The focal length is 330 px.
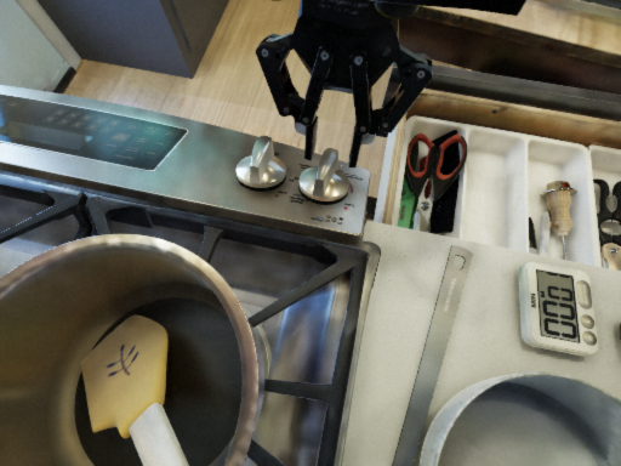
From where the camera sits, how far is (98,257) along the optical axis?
20.2cm

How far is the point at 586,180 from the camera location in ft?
1.639

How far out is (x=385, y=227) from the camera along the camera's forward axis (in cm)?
35.0

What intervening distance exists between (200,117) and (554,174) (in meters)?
1.417

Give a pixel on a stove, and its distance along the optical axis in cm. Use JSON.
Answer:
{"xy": [285, 242], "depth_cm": 30.1}

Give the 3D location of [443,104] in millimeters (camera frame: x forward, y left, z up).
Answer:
(517, -209, 202)

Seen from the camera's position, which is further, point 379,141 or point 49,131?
point 379,141

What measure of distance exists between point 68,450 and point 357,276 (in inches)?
9.78

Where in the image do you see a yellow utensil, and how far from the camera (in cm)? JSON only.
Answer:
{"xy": [123, 388], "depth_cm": 20.3}

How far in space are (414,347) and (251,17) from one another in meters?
1.982

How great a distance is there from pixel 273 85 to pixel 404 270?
21.2cm

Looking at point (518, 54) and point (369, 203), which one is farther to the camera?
point (369, 203)

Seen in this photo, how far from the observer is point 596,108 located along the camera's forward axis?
1.568ft

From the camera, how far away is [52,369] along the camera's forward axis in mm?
240

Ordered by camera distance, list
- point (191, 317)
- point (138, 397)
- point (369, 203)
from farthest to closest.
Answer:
point (369, 203) → point (191, 317) → point (138, 397)

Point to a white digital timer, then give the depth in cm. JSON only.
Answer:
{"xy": [557, 300], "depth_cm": 30.4}

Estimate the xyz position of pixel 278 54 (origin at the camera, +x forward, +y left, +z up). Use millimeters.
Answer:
(260, 25, 141)

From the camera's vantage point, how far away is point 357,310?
28.4 cm

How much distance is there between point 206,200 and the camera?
1.070ft

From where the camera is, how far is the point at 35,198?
0.323 m

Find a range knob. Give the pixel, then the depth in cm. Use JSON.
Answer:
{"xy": [334, 182], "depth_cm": 33.1}
